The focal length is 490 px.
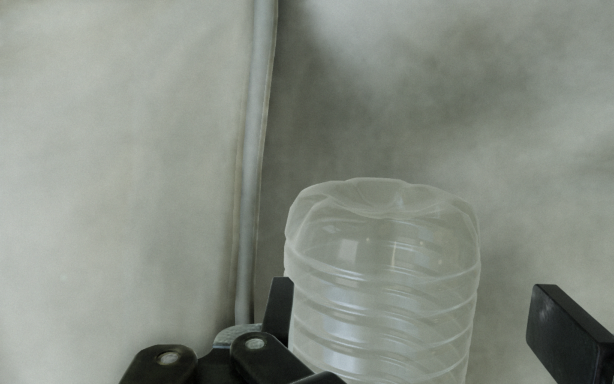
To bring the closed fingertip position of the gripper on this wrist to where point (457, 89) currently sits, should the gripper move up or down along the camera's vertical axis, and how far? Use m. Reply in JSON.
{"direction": "up", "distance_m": 0.069}

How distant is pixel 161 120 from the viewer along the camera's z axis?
121mm

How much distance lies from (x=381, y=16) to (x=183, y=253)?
8.5 cm

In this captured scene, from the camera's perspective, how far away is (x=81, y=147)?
4.61 inches

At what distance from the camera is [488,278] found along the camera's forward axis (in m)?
0.22

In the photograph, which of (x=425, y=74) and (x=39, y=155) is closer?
(x=39, y=155)

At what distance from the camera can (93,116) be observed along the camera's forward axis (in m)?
0.12

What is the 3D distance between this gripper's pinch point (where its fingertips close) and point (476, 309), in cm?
7.1

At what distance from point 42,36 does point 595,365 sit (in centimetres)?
15.8

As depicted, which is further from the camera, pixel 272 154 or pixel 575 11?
pixel 272 154

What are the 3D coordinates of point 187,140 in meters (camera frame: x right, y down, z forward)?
(-0.030, -0.013, 0.124)

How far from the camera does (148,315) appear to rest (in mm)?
125

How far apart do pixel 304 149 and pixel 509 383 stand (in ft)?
0.48

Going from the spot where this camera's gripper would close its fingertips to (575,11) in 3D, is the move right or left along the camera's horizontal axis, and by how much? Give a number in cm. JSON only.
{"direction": "right", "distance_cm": 4.1}

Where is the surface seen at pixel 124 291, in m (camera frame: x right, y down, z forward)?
(-0.046, 0.025, 0.122)

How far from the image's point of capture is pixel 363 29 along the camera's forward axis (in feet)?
0.47

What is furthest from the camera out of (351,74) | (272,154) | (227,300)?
(272,154)

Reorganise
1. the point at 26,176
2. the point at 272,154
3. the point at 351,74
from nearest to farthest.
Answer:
the point at 26,176
the point at 351,74
the point at 272,154

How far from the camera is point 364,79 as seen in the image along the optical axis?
0.16 m

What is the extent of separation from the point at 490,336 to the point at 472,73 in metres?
0.13

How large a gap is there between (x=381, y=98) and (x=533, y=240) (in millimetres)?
100

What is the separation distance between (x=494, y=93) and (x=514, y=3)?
3.4 cm

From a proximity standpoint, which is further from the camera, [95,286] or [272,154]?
[272,154]

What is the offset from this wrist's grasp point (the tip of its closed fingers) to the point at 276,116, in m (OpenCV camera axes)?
(-0.045, -0.063, 0.008)

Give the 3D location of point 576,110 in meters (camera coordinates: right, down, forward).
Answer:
(0.092, -0.028, 0.167)

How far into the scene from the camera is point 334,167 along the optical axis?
0.19 m

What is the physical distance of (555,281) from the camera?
21.4cm
